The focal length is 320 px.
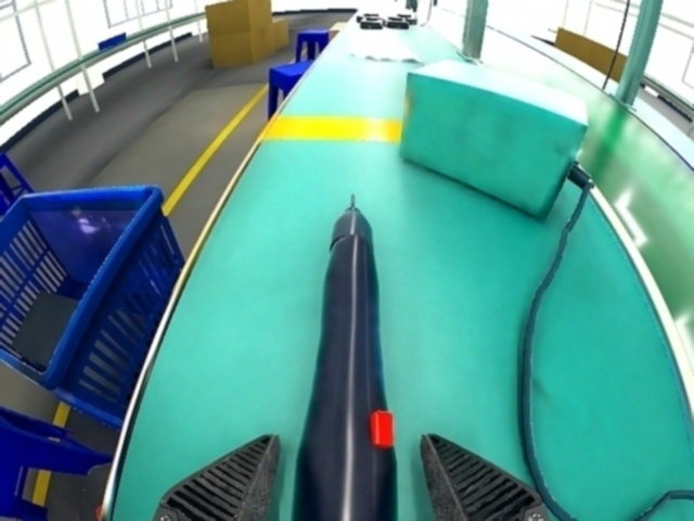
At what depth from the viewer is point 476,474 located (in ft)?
0.267

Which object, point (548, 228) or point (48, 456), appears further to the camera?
point (48, 456)

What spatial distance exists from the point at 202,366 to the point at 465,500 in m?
0.146

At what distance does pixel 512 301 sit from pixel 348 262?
0.112 metres

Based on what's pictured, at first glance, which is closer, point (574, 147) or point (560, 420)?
point (560, 420)

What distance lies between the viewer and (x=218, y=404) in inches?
5.72

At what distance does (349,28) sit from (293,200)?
106.9 centimetres

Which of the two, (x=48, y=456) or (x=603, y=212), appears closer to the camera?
(x=603, y=212)

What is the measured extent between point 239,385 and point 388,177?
0.209m

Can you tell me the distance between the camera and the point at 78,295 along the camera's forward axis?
0.802 metres

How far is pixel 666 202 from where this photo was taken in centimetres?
29.7

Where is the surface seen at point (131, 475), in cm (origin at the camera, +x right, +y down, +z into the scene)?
(-11.2, 11.2, 11.3)

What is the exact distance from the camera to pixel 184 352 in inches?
6.46

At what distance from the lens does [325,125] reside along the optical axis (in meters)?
0.350

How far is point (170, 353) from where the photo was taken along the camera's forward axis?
0.535ft

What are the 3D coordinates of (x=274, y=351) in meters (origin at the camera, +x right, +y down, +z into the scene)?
(-0.040, 0.050, 0.168)

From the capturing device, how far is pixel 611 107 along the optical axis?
1.923 feet
